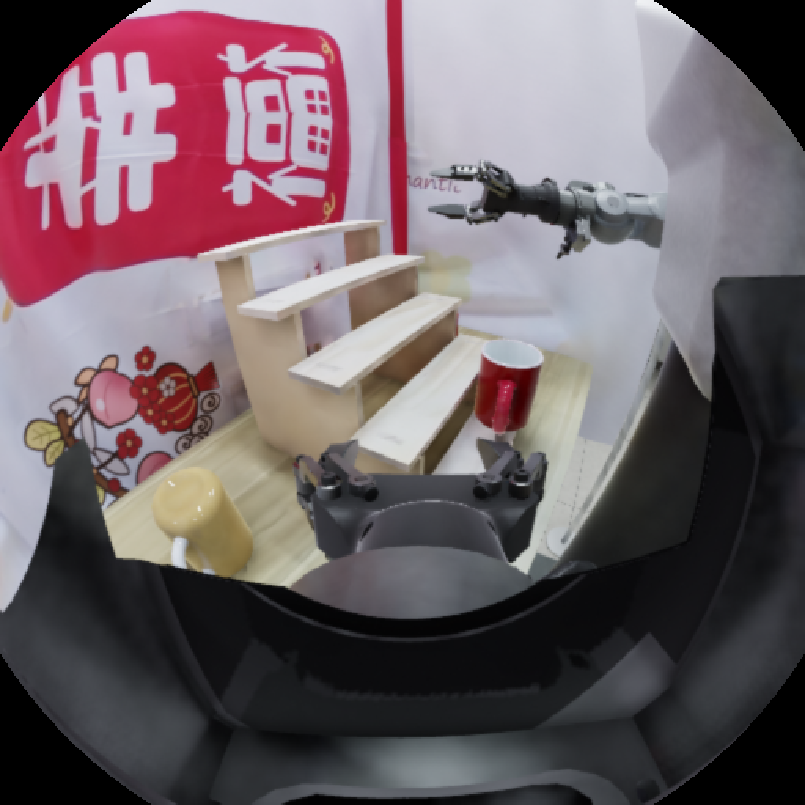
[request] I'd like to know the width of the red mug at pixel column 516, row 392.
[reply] It's about 73 millimeters across.
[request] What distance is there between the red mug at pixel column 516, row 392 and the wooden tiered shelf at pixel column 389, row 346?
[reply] Roughly 158 millimeters in a straight line.
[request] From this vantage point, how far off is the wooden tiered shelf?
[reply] Around 342 millimeters.
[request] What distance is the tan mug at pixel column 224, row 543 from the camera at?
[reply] The depth is 265 millimeters.
